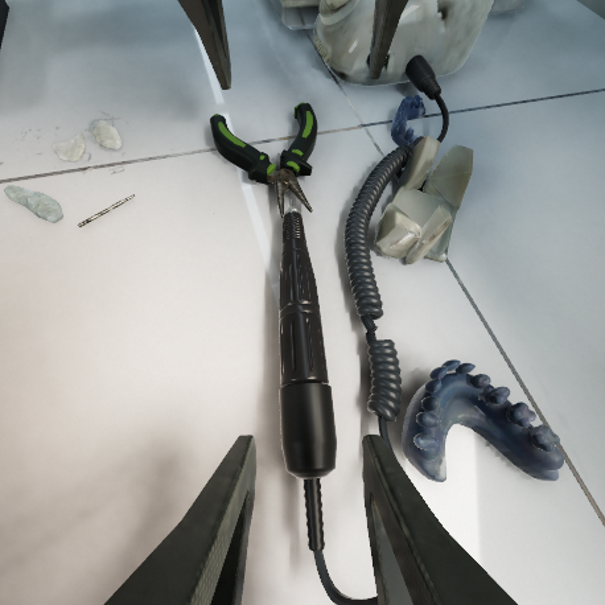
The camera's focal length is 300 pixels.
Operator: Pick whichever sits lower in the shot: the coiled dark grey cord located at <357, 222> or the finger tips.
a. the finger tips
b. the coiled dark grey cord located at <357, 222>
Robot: a
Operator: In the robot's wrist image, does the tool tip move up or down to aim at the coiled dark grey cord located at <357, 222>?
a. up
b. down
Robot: a
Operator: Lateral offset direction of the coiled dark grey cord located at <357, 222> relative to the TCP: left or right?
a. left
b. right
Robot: b
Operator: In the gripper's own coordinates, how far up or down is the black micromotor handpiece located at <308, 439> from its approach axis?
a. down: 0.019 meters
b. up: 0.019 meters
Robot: a
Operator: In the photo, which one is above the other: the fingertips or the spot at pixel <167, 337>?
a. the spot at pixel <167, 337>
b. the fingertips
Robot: a
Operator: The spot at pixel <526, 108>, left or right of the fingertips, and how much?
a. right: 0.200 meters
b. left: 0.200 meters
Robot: a
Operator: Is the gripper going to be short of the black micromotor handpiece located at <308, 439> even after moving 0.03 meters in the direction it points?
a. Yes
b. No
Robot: b
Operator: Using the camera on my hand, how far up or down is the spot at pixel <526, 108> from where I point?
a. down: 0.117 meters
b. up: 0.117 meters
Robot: b
